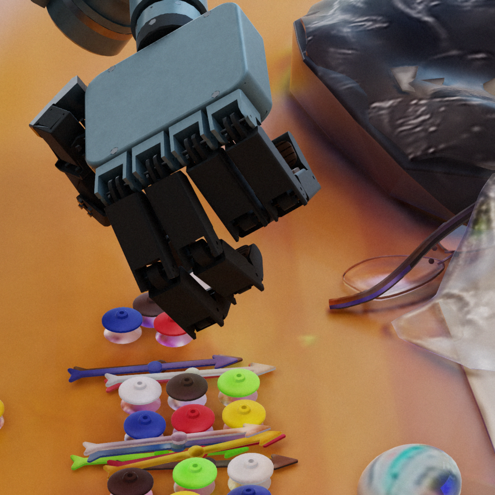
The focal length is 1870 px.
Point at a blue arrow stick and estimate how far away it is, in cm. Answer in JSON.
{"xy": [219, 361], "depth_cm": 109.3}
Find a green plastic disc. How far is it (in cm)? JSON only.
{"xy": [198, 477], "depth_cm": 99.7}
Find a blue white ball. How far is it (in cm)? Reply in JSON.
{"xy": [424, 478], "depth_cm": 96.6}
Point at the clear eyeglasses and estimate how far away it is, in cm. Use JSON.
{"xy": [407, 277], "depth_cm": 116.2}
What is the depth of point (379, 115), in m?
1.224
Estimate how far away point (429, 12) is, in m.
1.293
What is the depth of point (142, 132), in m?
1.041
